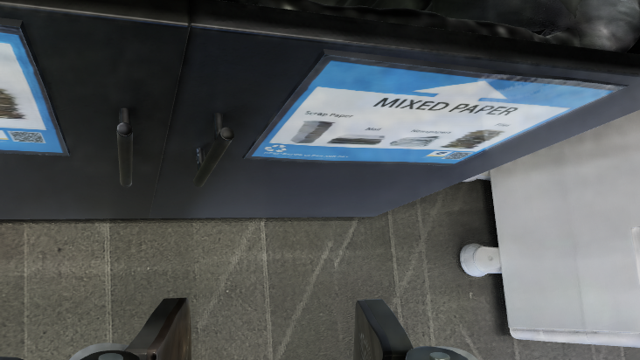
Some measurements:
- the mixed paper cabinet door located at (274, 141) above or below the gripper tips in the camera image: Above.
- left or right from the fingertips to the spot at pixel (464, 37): Right.
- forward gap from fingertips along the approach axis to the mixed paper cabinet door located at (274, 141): 374 millimetres.
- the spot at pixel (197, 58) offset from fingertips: Left 53 millimetres, up 115 millimetres and forward 216 millimetres.
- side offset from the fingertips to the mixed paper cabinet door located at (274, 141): Right 1 millimetre.
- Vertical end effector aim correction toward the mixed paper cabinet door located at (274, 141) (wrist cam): Up.
